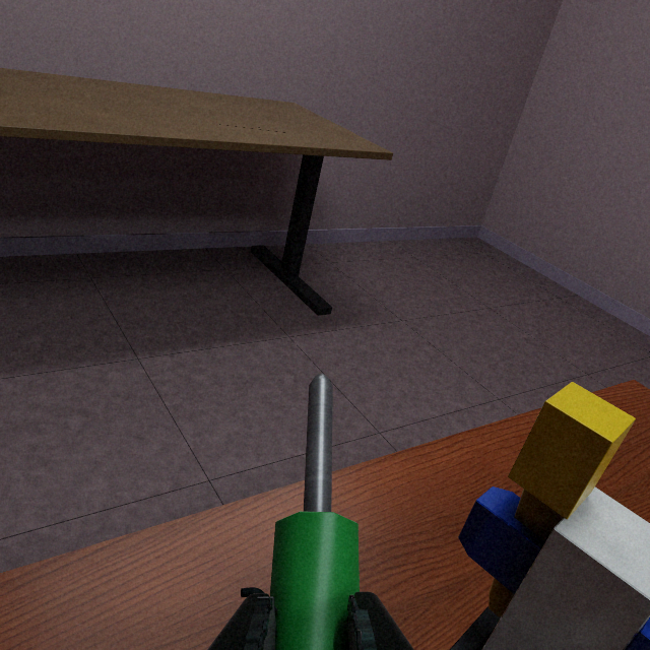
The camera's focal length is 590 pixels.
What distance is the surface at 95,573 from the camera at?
About 48.8 centimeters.
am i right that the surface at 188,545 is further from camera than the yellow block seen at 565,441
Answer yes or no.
Yes.
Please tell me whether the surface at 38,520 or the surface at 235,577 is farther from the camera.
The surface at 38,520.
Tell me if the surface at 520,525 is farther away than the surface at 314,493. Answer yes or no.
Yes.
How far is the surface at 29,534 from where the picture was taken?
About 133.5 centimeters.
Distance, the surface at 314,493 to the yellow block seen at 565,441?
About 6.2 centimeters.
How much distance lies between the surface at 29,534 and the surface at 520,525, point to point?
About 145.0 centimeters.
